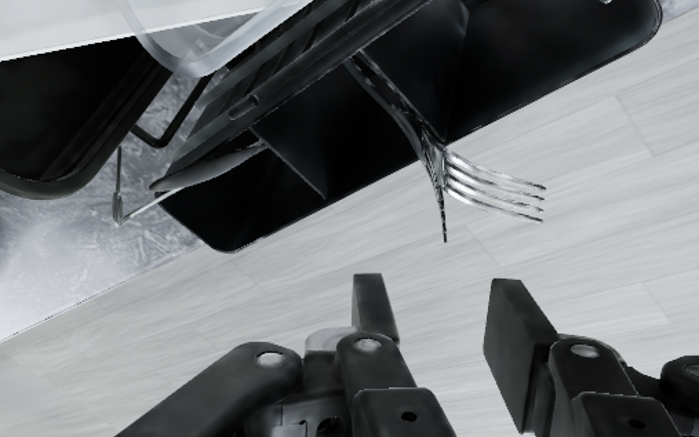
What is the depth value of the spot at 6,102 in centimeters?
Looks like 30.5 centimeters.

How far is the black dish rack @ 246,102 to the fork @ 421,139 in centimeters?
About 8.0 centimeters apart.

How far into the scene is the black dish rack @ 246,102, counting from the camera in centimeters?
The camera is 30.4 centimeters from the black dish rack @ 246,102.

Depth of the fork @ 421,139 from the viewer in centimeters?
It's 28.7 centimeters away.

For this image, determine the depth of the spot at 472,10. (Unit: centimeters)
Depth: 36.9 centimeters.

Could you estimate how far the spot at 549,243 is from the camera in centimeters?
Close to 173.8 centimeters.

